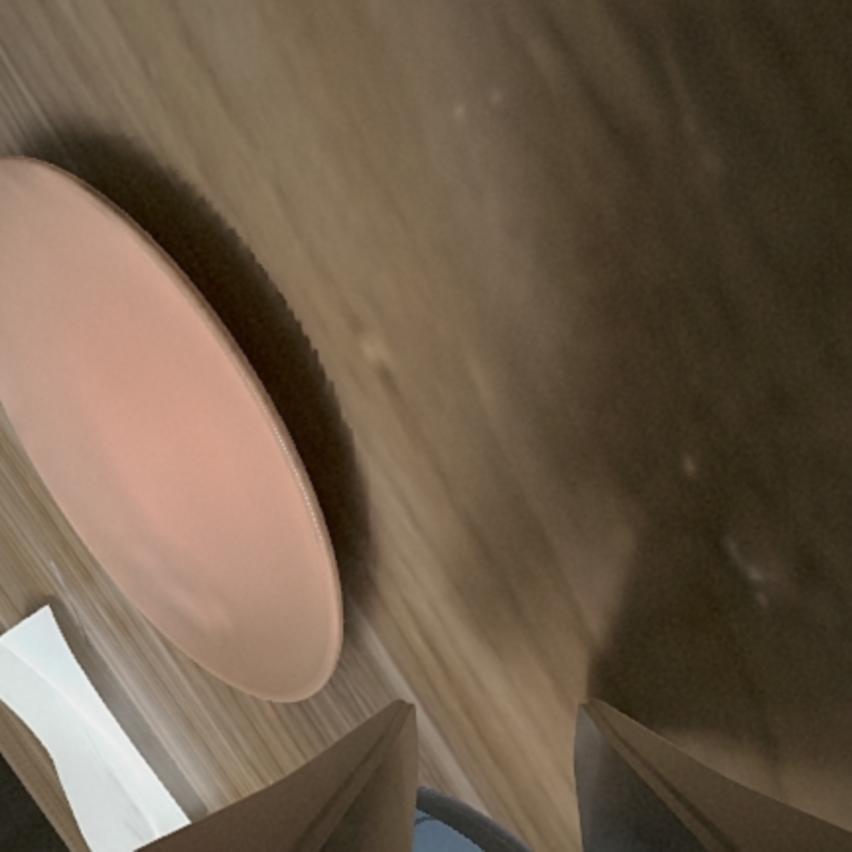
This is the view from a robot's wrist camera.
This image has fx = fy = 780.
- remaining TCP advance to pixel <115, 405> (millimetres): 61
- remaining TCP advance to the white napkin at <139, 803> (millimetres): 127
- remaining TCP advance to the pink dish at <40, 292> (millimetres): 68
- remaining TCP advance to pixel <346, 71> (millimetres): 23
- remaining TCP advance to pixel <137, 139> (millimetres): 50
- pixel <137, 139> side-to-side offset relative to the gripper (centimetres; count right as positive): -5
